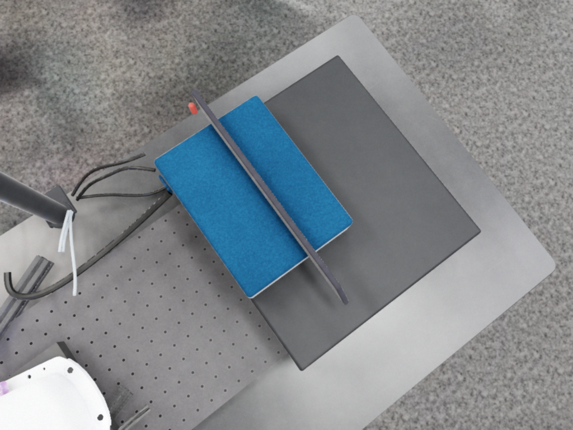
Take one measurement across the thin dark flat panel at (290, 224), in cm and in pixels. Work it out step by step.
Actual size: about 35.2 cm
Opposite edges: (191, 90), (348, 303)
Size in pixels = sqrt((348 - 191)^2 + (303 - 90)^2) = 265 px
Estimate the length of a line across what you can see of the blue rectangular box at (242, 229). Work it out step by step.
Actual size: about 23.0 cm
Opposite edges: (179, 143), (278, 278)
Size in pixels = sqrt((278 - 179)^2 + (278 - 143)^2) = 167 px
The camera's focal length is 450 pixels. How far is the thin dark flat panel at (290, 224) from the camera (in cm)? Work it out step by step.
Distance from the camera = focal length * actual size / size in pixels = 450 * 35.2 / 265 = 59.8 cm
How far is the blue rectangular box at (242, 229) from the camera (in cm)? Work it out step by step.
Distance from the camera = focal length * actual size / size in pixels = 450 * 23.0 / 167 = 62.0 cm
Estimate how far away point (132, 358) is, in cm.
70.7
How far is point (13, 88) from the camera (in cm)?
158.2
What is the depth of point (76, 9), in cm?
165.2
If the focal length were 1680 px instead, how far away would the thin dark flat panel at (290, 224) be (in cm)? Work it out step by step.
Distance from the camera = focal length * actual size / size in pixels = 1680 * 35.2 / 265 = 223.2 cm
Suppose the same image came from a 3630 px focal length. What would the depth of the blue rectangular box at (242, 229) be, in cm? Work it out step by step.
Distance from the camera = focal length * actual size / size in pixels = 3630 * 23.0 / 167 = 499.9 cm
